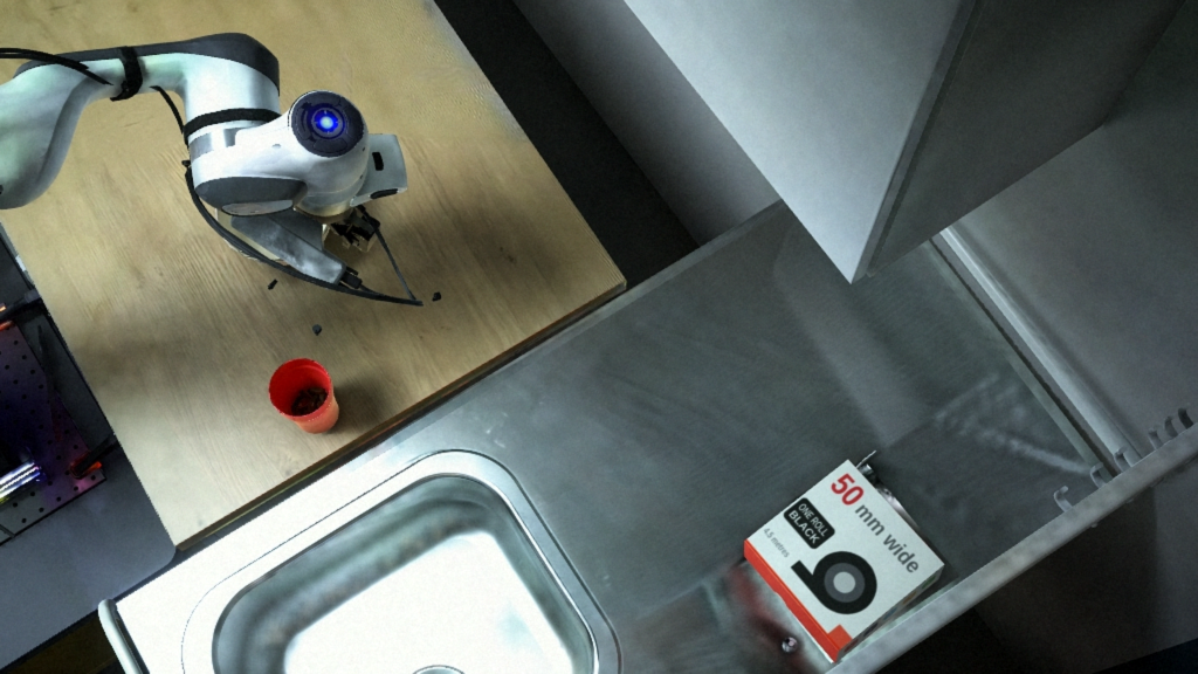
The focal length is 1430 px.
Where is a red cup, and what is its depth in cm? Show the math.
Position in the image: (291, 370)
Opposite edges: (285, 417), (328, 374)
Apparent size = √((328 − 285)² + (417 − 374)²) = 61 px
Actual size ≈ 7.6 cm
Depth = focal length × actual size ÷ apparent size = 1430 × 7.6 ÷ 61 = 178.2 cm
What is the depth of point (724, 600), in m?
1.714
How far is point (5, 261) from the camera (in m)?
2.006
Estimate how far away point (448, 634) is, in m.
1.851
